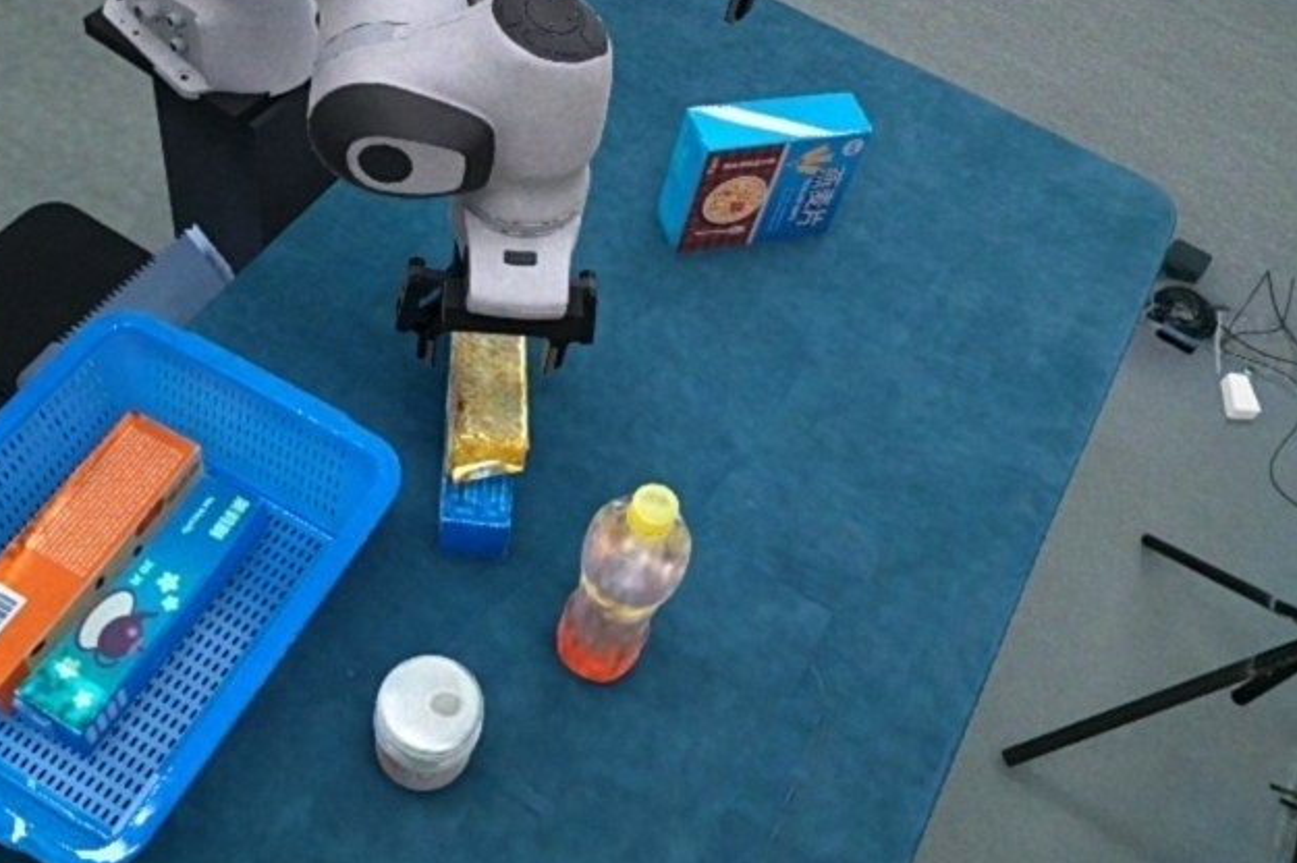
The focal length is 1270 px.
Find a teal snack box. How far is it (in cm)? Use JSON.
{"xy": [125, 650], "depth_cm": 87.4}
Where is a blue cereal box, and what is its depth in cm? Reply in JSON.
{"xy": [806, 142], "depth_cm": 112.9}
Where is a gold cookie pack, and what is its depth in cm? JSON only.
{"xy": [497, 428], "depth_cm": 96.1}
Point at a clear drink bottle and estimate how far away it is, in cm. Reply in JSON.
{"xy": [640, 567], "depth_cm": 80.6}
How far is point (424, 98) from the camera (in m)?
0.72
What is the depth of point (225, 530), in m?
0.94
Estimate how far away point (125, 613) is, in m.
0.89
